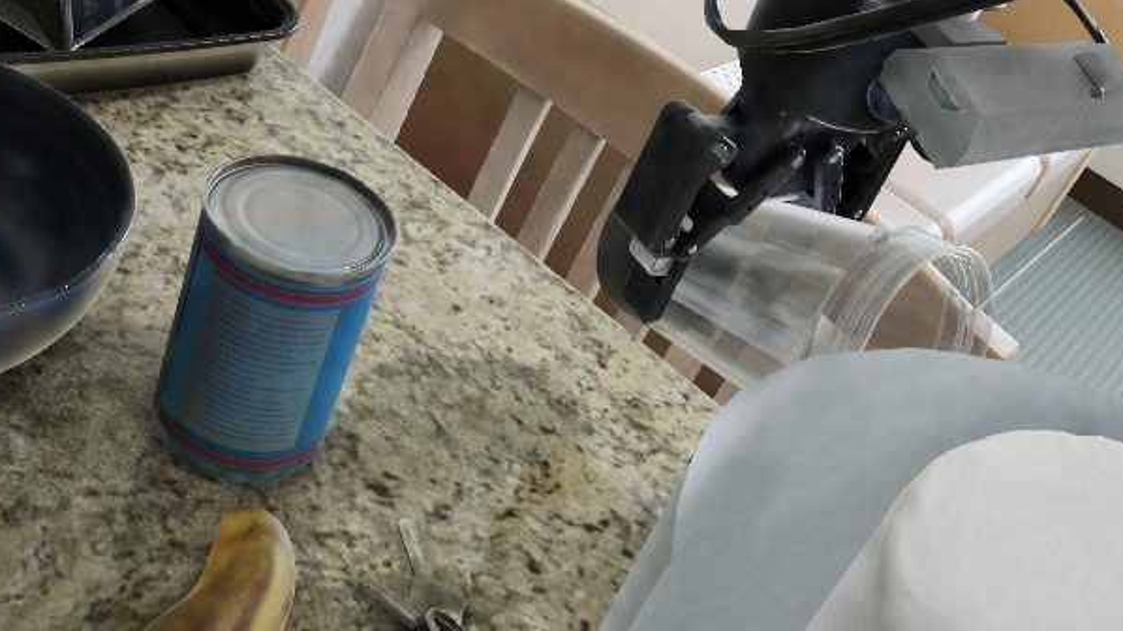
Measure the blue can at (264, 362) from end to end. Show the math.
True size ≈ 13.3 cm
Endpoints: (236, 482), (313, 159)
Apparent size = √((313 - 236)² + (482 - 159)²) = 332 px
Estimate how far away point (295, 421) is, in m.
0.515
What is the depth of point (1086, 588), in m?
0.202
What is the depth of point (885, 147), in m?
0.587
